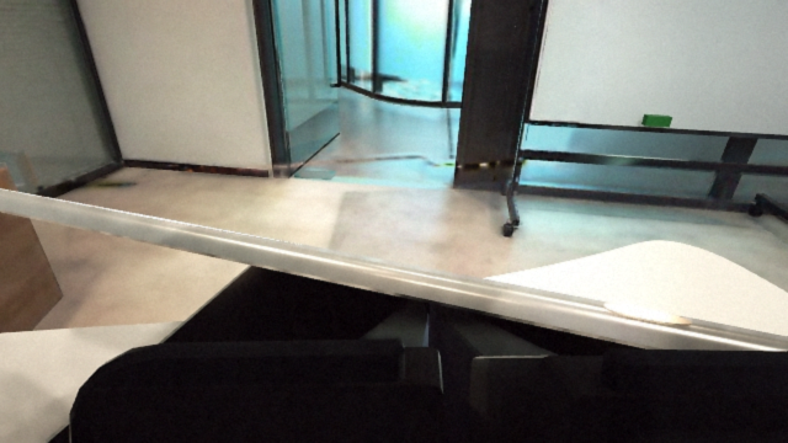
Depth aside, aligning with the surface at x=62, y=433 needs a move of 16.2 cm to the left and 8.8 cm down.
With respect to the gripper tips, the lateral displacement of the surface at x=745, y=311 is 25.7 cm to the right.
The approach-axis offset between the TCP and the surface at x=745, y=311 is 18.3 cm.
Along the camera's viewing axis, the surface at x=62, y=433 is 18.7 cm out.
Distance from the claw tips to the surface at x=266, y=310 is estimated at 18.9 cm.
